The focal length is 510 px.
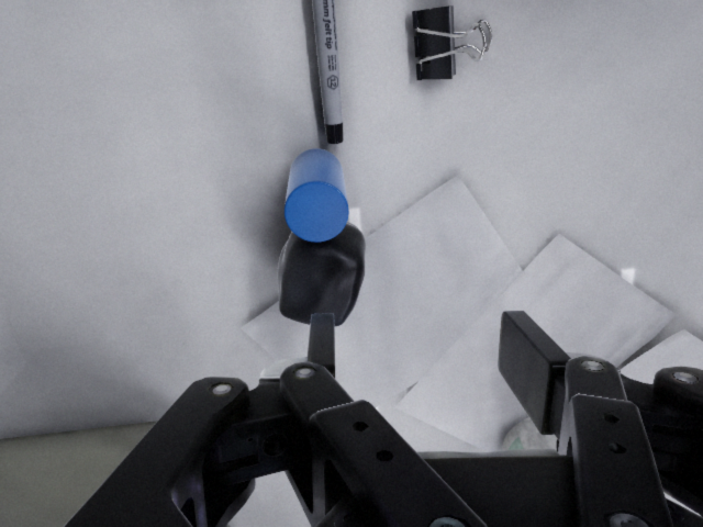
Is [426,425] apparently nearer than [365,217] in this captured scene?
No

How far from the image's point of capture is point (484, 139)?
11.31 inches

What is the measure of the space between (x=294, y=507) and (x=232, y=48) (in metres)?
0.343

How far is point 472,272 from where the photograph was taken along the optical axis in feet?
1.059

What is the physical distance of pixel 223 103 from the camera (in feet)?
0.886

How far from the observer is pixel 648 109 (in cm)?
28.5

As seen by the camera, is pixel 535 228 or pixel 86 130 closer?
pixel 86 130

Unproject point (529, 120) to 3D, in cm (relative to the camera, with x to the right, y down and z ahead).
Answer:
(9.9, -7.9, 28.4)

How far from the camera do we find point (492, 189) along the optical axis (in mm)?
301

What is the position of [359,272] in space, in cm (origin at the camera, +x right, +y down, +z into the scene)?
(0.4, 0.5, 26.5)

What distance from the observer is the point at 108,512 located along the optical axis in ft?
0.256

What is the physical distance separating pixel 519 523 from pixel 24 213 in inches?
12.04

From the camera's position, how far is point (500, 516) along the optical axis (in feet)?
0.265

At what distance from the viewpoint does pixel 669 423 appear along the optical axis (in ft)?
0.378

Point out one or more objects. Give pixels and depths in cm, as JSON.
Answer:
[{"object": "black binder clip", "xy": [438, 20], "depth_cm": 24.6}, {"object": "blue cylinder", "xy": [305, 205], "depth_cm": 23.4}, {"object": "marker pen", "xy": [326, 34], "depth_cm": 24.7}]

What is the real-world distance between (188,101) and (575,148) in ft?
0.705

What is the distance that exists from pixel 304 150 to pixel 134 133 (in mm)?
91

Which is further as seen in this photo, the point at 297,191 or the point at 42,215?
the point at 42,215
